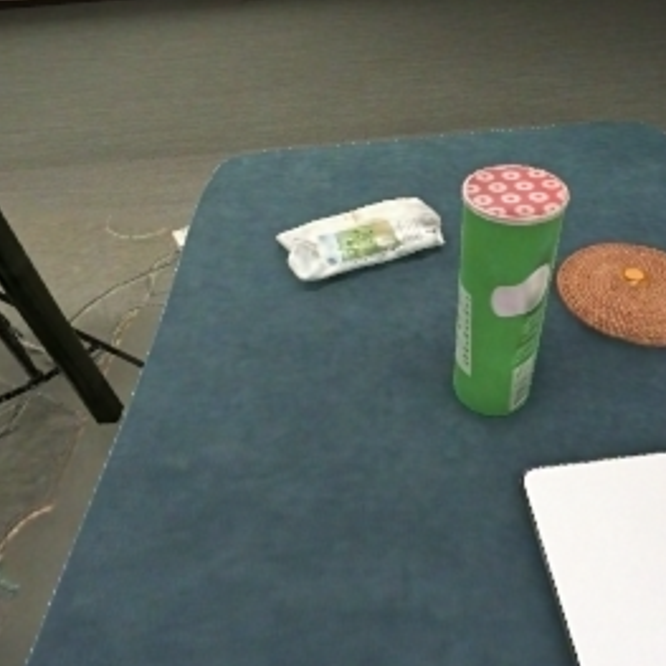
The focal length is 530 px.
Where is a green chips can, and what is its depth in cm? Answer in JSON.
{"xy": [492, 330], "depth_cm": 39.5}
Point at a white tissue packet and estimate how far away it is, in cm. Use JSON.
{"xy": [317, 239], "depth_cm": 61.8}
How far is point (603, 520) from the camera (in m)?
0.38
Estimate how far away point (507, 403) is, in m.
0.45
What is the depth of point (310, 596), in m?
0.36
